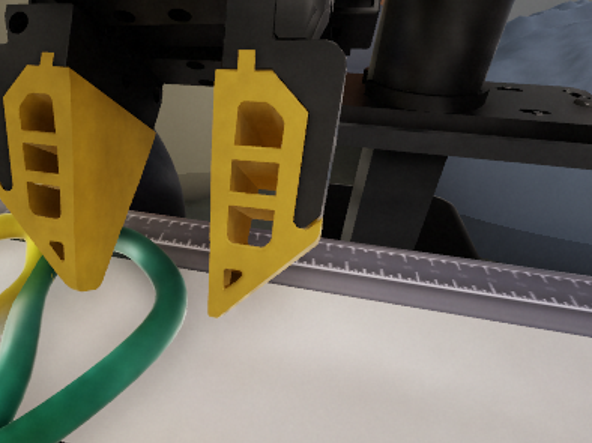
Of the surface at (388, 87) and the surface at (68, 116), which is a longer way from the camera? the surface at (388, 87)
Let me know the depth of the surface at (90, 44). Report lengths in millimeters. roughly 103 mm
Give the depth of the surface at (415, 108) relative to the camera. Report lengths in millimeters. roughly 258 mm
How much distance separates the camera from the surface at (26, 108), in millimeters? roughly 99 mm
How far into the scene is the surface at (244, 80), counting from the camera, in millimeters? roughly 91 mm
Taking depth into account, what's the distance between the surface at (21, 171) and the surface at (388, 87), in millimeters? roughly 209 mm
